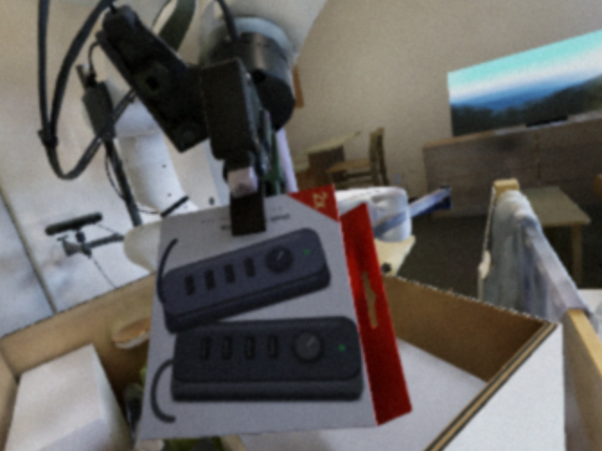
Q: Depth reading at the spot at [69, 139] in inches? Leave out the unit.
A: 56
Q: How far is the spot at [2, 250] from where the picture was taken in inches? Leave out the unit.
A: 47
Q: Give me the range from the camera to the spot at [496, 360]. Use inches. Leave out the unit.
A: 10
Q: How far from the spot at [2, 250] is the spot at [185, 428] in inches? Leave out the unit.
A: 58
